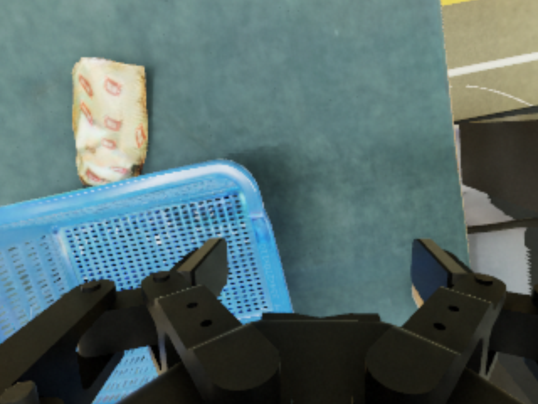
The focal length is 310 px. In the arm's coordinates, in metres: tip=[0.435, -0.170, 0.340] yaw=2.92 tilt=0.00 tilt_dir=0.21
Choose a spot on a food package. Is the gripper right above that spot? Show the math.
Food package: pixel (121, 125)
Going straight down, the gripper lands at: (317, 176)
Error right in the image: about -0.235 m
Error up in the image: about 0.065 m
Image right, in the arm's axes = (cos(yaw), sin(yaw)) = (cos(2.92), sin(2.92)) = (-0.976, 0.220)
Image up, in the arm's axes = (-sin(yaw), cos(yaw)) = (-0.220, -0.976)
Move = error right * image right + error up * image up = -0.235 * (-0.976, 0.220) + 0.065 * (-0.220, -0.976) = (0.215, -0.115) m
Goal = tip + move = (0.435, -0.170) + (0.215, -0.115) = (0.650, -0.285) m
Length of the move = sqrt(0.215^2 + (-0.115)^2) = 0.244 m
Lined up (within 0.02 m)? 0.244 >= 0.02, so no
